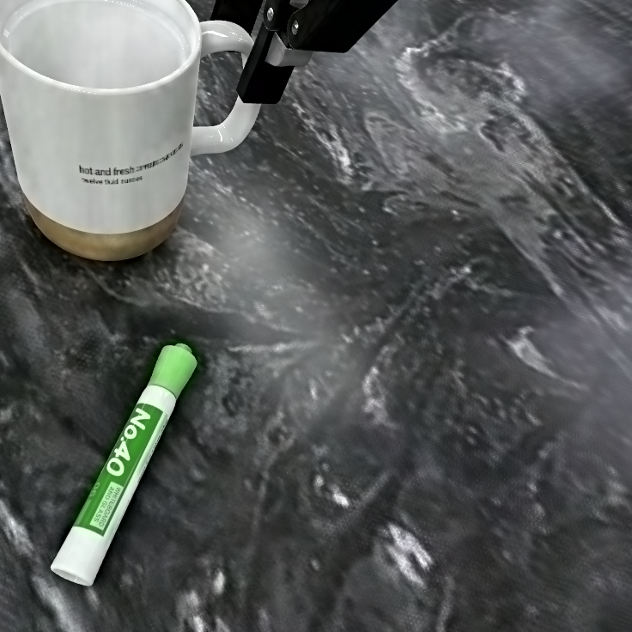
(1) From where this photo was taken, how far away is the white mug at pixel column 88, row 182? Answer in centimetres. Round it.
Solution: 30
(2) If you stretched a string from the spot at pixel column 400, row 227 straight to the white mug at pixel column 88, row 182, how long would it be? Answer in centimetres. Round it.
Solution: 20
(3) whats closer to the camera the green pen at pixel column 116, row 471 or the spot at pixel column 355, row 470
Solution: green pen at pixel column 116, row 471
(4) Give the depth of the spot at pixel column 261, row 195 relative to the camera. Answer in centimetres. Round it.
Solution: 41
